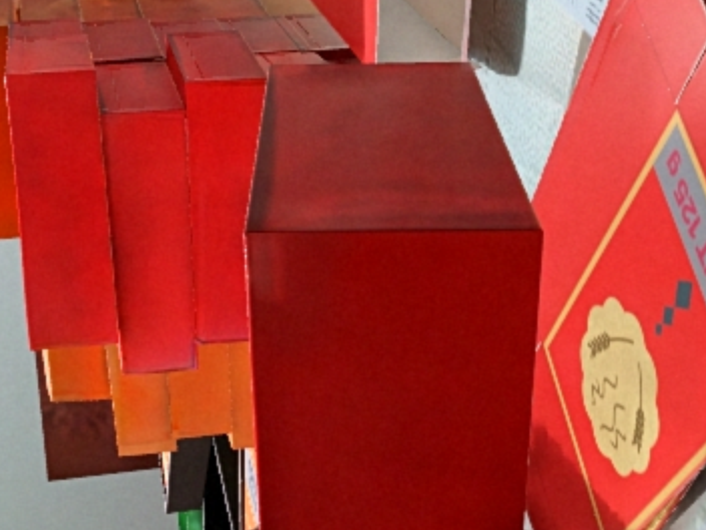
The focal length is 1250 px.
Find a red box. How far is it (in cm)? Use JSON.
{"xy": [422, 211], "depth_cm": 18.9}
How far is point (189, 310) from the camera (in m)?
0.700
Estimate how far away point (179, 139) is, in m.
0.654
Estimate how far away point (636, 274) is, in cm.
42.8
